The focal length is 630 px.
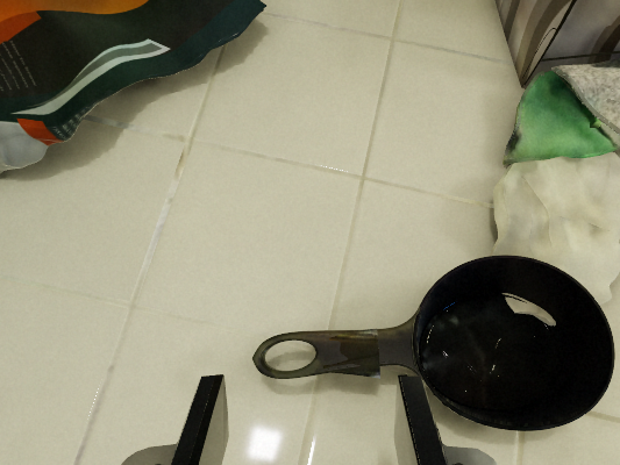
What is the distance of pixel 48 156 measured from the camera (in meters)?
0.388

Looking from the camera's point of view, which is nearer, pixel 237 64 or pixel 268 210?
pixel 268 210

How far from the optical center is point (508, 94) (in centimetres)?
41.3

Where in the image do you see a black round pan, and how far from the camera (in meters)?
(513, 378), 0.335 meters

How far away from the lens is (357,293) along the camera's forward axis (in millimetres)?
357

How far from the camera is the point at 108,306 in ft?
1.156

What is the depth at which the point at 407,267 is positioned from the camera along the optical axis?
36.4 cm

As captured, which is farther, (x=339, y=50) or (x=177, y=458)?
(x=339, y=50)

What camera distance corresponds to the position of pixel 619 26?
1.194 ft

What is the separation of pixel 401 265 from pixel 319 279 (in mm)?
49

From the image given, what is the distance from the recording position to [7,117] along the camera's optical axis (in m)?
0.340

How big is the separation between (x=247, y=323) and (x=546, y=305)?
166 millimetres

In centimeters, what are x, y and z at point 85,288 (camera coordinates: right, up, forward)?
(-12.7, -3.2, 35.6)

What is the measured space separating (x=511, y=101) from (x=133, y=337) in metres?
0.279

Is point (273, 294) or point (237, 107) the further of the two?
point (237, 107)

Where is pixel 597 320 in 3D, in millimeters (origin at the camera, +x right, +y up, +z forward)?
(143, -44, 310)

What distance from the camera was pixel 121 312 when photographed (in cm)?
35.1

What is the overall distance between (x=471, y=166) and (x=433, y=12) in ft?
0.407
